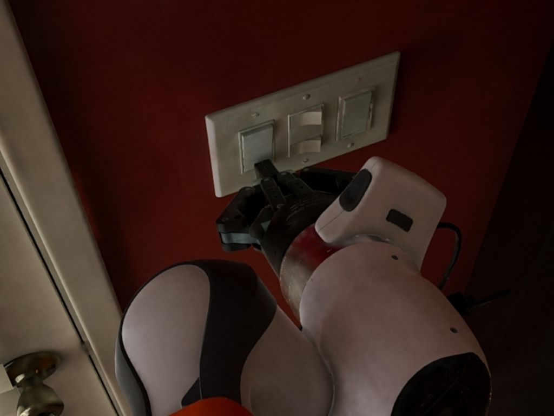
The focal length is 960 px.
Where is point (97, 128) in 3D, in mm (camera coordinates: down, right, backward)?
(-60, -136, -726)

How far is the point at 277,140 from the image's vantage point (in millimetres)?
827

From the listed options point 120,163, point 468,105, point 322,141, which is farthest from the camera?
point 468,105

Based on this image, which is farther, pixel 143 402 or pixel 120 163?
pixel 120 163

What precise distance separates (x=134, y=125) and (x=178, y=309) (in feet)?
0.829

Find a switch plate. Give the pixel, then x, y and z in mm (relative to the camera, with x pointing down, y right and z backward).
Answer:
(218,135), at (-59, -48, -787)

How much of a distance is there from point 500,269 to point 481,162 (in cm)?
13.5

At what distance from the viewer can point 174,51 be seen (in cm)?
68.9

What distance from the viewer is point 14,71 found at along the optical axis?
0.620 metres

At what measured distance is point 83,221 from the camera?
0.792 m

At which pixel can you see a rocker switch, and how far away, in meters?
(295, 148), 0.847 meters

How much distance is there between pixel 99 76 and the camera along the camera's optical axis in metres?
0.679

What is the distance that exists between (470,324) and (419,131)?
407mm

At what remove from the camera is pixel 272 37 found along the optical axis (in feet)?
2.358

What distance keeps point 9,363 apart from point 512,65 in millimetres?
580

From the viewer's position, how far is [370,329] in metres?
0.556

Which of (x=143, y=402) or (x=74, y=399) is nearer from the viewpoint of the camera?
(x=143, y=402)

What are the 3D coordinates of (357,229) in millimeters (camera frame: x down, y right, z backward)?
(14, 53, -637)

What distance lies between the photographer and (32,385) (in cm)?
99.1

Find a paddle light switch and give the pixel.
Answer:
(352, 122)
